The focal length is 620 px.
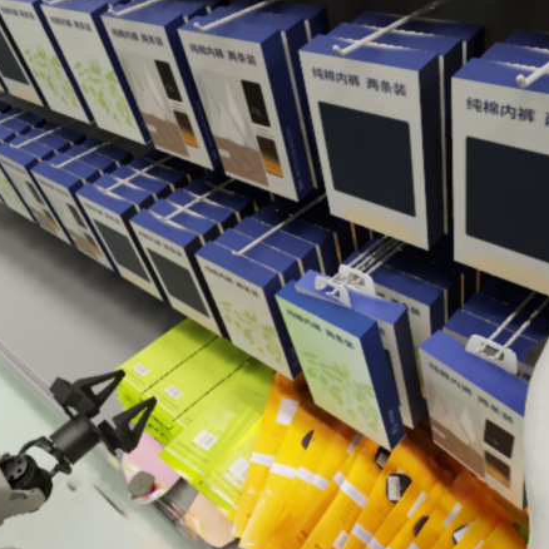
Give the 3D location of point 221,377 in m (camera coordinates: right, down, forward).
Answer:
(-0.098, 0.189, 1.132)

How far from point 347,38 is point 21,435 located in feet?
4.017

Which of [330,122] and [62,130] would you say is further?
[62,130]

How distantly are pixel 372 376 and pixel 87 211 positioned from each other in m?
0.572

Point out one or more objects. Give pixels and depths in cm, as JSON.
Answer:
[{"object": "leaf patterned box", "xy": [362, 399], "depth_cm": 76.7}, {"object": "green packet", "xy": [197, 458], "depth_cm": 98.8}, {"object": "orange packet", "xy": [468, 518], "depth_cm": 92.3}]

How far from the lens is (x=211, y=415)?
3.453ft

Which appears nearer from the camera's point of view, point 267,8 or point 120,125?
point 267,8

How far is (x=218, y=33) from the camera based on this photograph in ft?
2.153

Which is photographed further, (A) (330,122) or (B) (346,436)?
(B) (346,436)

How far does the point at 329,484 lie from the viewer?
0.889 metres

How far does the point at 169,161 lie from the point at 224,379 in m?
0.407

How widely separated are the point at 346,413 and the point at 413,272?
0.206 meters

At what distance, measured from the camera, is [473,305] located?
2.308ft

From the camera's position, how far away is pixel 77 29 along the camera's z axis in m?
0.838

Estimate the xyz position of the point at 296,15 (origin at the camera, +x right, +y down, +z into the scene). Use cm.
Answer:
(2.2, -27.1, 67.1)

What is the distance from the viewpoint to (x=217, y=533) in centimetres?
101.2

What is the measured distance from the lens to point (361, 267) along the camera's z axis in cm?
77.5

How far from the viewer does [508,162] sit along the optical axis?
51.7 centimetres
